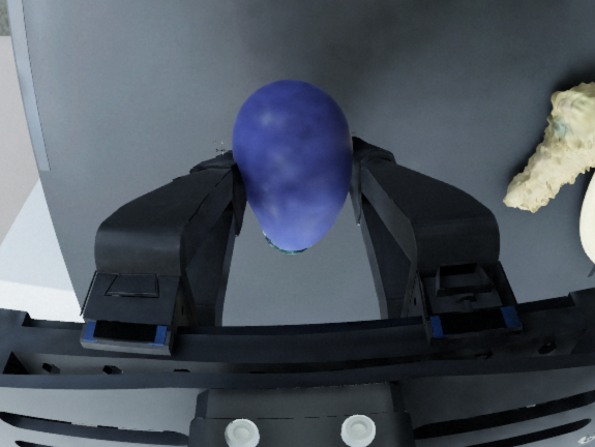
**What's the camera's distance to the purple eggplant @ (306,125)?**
approx. 5.2 inches

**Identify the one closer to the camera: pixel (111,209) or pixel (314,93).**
pixel (314,93)

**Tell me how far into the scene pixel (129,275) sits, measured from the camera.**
approx. 3.8 inches

